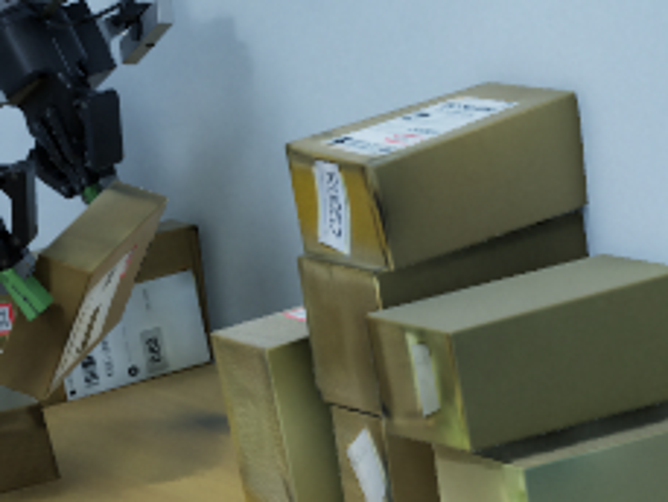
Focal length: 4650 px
> Camera distance of the spot at pixel (421, 243)? Tell me briefly.
In this image, the depth of the spot at pixel (421, 243) is roughly 3.18 m.
> Camera distance of the brown box seen at (88, 249)? Tell me briefly.
In this image, the depth of the brown box seen at (88, 249) is roughly 3.36 m.
> Camera distance of the spot at pixel (614, 459)? Tell me briefly.
In this image, the depth of the spot at pixel (614, 459) is roughly 3.10 m.
> Camera distance of the spot at pixel (404, 383)? Tell me briefly.
In this image, the depth of the spot at pixel (404, 383) is roughly 3.13 m.
> Camera distance of the spot at pixel (646, 232)? Tell me briefly.
In this image, the depth of the spot at pixel (646, 232) is roughly 3.19 m.
